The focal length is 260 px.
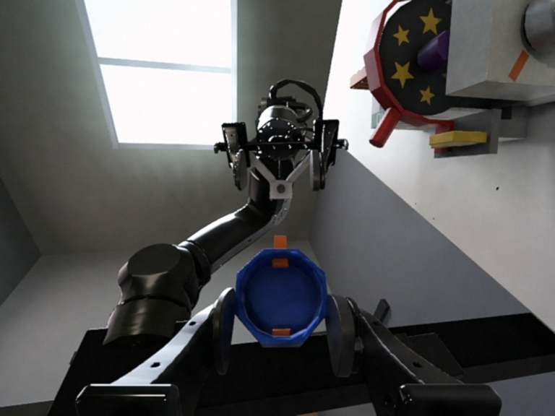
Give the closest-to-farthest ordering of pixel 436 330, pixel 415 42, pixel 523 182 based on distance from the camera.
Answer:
1. pixel 415 42
2. pixel 523 182
3. pixel 436 330

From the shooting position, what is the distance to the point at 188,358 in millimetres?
113

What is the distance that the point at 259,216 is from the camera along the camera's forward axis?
1.770 feet

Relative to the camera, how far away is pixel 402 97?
0.917 feet

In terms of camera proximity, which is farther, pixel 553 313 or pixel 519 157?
pixel 519 157

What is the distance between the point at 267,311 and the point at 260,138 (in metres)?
0.228

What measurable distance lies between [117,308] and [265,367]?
0.184 m

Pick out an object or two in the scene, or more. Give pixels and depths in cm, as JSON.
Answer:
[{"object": "blue octagonal cylinder", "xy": [282, 301], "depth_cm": 18.6}]

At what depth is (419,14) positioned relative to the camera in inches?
10.77

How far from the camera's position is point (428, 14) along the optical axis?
0.275 meters

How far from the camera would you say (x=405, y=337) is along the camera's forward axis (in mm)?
299

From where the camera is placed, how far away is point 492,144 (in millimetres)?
251

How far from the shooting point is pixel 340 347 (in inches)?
5.14

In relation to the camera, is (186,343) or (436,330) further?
(436,330)

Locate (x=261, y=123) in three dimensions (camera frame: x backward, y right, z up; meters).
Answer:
(-0.335, -0.021, 0.109)

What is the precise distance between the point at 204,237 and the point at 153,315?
15.2 centimetres

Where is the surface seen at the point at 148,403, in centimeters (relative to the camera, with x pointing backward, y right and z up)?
(-7.7, -3.8, -5.8)

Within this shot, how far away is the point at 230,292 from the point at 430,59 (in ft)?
0.967
